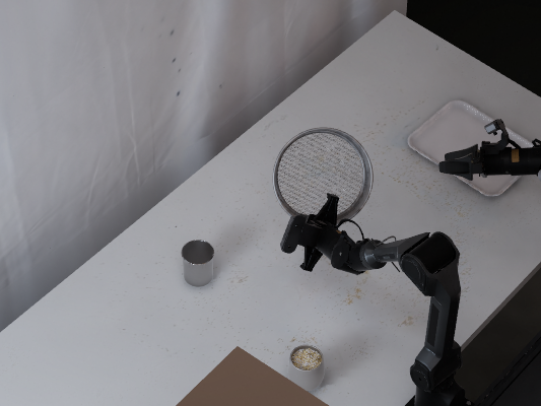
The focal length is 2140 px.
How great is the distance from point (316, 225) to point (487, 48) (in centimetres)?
189.8

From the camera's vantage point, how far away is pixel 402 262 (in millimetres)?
4022

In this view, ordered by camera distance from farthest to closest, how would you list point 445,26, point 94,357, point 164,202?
point 445,26, point 164,202, point 94,357

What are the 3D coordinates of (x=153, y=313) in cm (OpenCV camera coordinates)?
(-24.5, 23.1, 448.1)

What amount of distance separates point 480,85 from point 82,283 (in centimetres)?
106.4

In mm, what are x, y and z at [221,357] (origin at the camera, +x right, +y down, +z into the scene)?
(-100, 319, 4405)

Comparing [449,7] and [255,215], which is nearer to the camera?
[255,215]

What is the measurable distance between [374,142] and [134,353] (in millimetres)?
789

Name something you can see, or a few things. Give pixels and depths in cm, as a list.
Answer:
- silver metal sieve (368, 171): 443.6 cm
- light grey cup (314, 380): 430.9 cm
- metal beaker (201, 258): 455.0 cm

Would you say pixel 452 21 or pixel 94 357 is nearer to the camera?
pixel 94 357

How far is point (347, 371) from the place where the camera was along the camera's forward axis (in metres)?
4.384

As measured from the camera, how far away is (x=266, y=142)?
4807 millimetres

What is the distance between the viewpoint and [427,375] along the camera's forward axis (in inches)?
163.97

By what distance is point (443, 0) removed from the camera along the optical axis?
6.206 meters

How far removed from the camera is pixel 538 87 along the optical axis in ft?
19.601

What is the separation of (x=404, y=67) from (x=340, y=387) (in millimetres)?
937

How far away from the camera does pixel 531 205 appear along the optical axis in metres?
4.689

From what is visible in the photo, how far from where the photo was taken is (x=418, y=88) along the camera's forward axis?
193.82 inches
